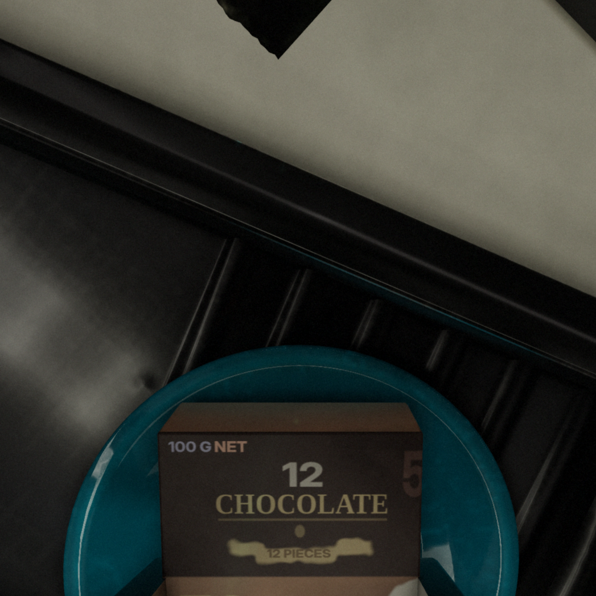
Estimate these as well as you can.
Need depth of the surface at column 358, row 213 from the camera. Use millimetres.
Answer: 116 millimetres
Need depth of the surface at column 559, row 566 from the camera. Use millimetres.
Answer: 151 millimetres
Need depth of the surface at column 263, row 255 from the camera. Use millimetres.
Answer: 144 millimetres
